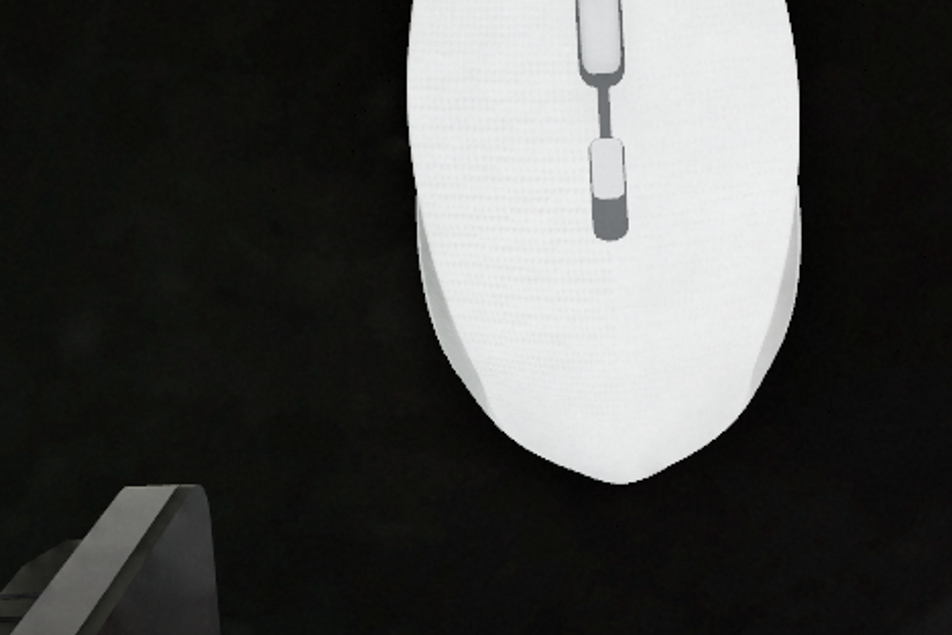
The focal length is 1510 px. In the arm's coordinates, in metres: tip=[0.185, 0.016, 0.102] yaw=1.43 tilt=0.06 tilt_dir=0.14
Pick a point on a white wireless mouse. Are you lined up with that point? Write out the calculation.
White wireless mouse: pixel (580, 239)
Going straight down, the gripper lands at: (614, 290)
Error right in the image ≈ -0.005 m
Error up in the image ≈ 0.007 m
Image right, in the arm's axes = (cos(yaw), sin(yaw)) = (cos(1.43), sin(1.43)) = (0.140, 0.990)
Image up, in the arm's axes = (-sin(yaw), cos(yaw)) = (-0.990, 0.140)
Move = error right · image right + error up · image up = -0.005 · (0.140, 0.990) + 0.007 · (-0.990, 0.140) = (-0.008, -0.004) m
Target = tip + move = (0.185, 0.016) + (-0.008, -0.004) = (0.177, 0.012) m
Distance to move = √((-0.008)² + (-0.004)²) = 0.009 m
Lined up (within 0.02 m)? 0.009 < 0.02, so yes
